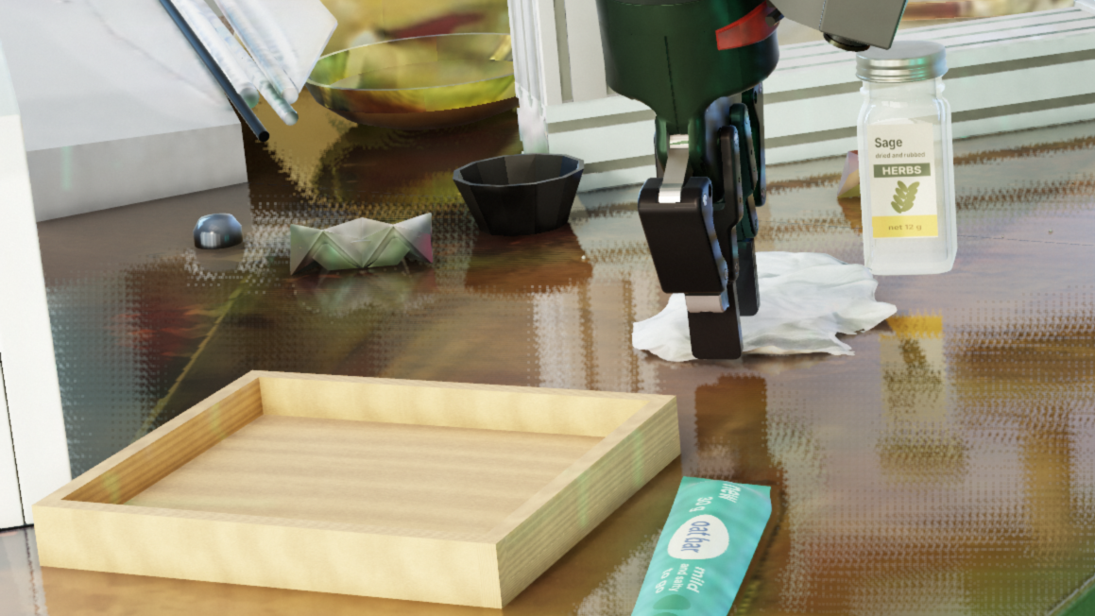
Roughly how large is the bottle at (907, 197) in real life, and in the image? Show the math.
True size: about 9.3 cm
Endpoints: (902, 83), (911, 274)
Size in pixels = sqrt((911 - 902)^2 + (274 - 83)^2) = 191 px
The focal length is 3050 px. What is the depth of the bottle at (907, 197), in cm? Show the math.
Distance = focal length * true size / size in pixels = 3050 * 9.3 / 191 = 148.5 cm
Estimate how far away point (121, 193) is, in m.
1.735
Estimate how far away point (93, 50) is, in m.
1.845
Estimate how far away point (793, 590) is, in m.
1.098
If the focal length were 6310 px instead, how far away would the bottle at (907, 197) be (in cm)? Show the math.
Distance = focal length * true size / size in pixels = 6310 * 9.3 / 191 = 307.2 cm
